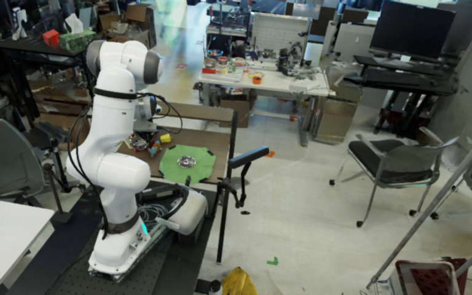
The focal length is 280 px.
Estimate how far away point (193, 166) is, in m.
1.57
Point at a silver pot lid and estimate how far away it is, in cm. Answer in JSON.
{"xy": [187, 160], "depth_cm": 157.8}
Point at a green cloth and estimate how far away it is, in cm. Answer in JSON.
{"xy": [203, 161], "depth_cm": 161.0}
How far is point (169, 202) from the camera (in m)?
1.26
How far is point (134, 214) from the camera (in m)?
0.97
